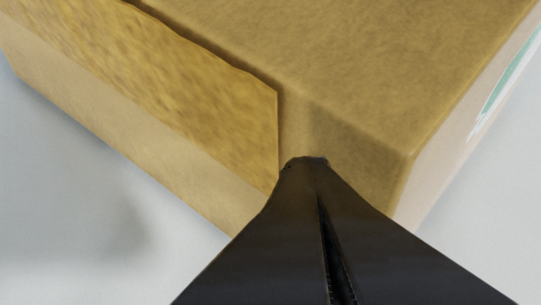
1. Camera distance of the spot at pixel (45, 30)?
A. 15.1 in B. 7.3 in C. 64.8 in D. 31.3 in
B.
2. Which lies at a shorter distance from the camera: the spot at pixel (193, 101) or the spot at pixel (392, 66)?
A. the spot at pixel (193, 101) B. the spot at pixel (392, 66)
B.
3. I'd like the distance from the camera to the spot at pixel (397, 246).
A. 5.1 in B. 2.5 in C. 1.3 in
B.
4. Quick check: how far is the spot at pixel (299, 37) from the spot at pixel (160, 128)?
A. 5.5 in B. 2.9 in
B.
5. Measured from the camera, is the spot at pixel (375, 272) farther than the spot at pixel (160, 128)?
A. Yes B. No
B.
